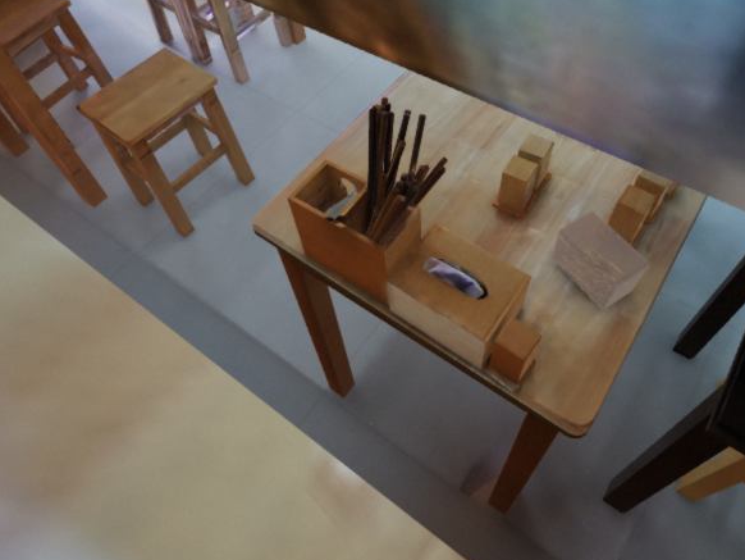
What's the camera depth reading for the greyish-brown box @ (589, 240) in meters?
The depth is 0.798 m.

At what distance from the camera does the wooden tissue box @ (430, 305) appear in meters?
I'd say 0.743 m.

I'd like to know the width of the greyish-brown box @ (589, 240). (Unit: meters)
Approximately 0.131 m.

